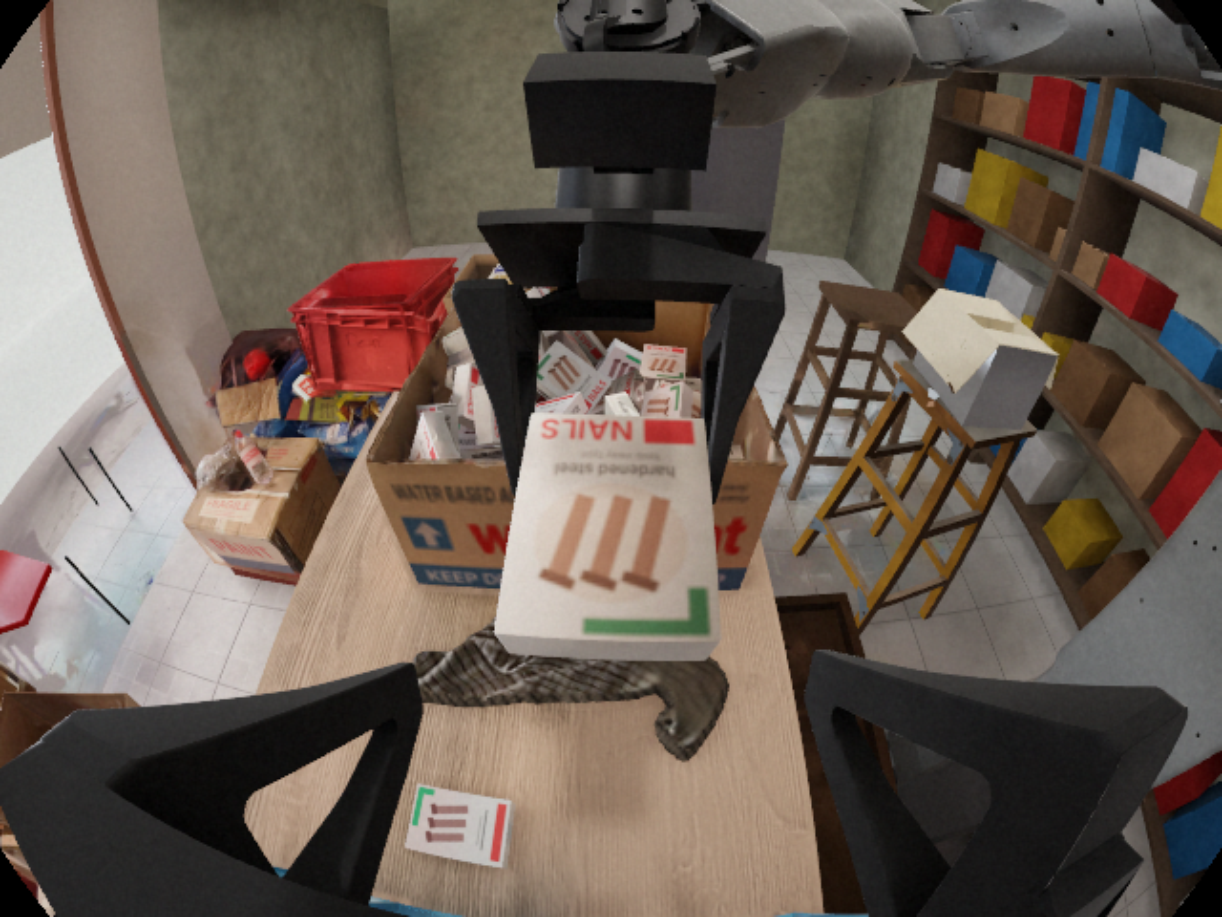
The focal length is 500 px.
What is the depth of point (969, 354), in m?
0.793
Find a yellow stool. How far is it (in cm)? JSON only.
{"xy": [867, 598], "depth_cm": 119.4}
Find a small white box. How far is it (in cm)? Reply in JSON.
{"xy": [482, 824], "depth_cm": 35.1}
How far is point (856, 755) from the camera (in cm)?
7.8
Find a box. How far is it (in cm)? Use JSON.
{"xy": [589, 520], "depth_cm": 16.3}
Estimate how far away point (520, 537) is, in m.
0.158
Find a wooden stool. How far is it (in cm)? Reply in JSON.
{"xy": [862, 310], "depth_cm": 134.6}
